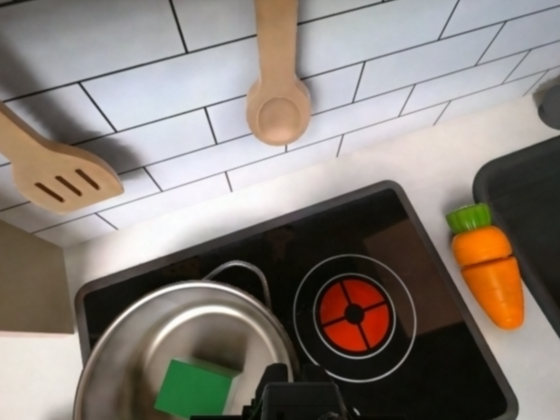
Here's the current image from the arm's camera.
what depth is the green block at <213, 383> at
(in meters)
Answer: 0.19 metres
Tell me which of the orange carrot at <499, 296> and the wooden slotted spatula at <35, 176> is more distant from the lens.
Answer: the orange carrot
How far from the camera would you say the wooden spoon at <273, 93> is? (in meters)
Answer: 0.16 metres
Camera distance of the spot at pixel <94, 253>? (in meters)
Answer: 0.27 metres
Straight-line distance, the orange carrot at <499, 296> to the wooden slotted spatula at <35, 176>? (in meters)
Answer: 0.28 metres
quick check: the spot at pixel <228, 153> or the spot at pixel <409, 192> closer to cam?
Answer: the spot at pixel <228, 153>
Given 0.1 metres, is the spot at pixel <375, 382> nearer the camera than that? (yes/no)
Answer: no
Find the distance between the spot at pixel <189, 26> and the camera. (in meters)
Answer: 0.14 metres
